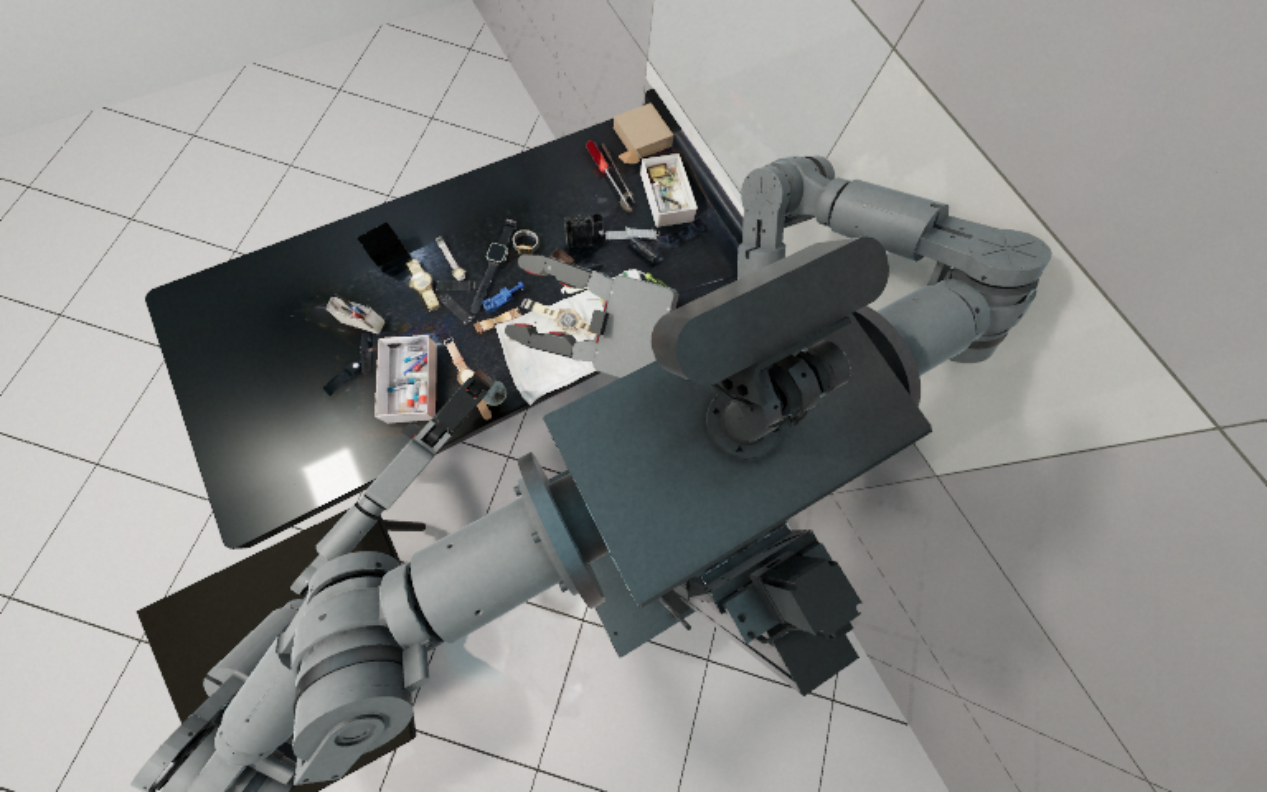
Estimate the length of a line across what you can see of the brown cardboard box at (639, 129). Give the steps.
True size ≈ 12.8 cm
Endpoints: (632, 109), (649, 154)
Size in the image = √((649 − 632)² + (154 − 109)²) = 48 px
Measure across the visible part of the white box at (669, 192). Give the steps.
True size ≈ 18.2 cm
Endpoints: (659, 156), (678, 224)
Size in the image = √((678 − 659)² + (224 − 156)²) = 71 px
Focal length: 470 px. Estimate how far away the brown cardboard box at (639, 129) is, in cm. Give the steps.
Distance = focal length × true size / size in the image = 470 × 12.8 / 48 = 125.3 cm
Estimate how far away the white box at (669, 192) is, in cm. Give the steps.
Distance = focal length × true size / size in the image = 470 × 18.2 / 71 = 120.5 cm
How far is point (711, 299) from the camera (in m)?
0.291
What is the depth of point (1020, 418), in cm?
72.6
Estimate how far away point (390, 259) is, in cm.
106.1
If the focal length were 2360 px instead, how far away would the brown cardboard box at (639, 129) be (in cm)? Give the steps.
Distance = focal length × true size / size in the image = 2360 × 12.8 / 48 = 629.3 cm
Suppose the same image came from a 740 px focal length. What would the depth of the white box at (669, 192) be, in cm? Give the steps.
Distance = focal length × true size / size in the image = 740 × 18.2 / 71 = 189.7 cm
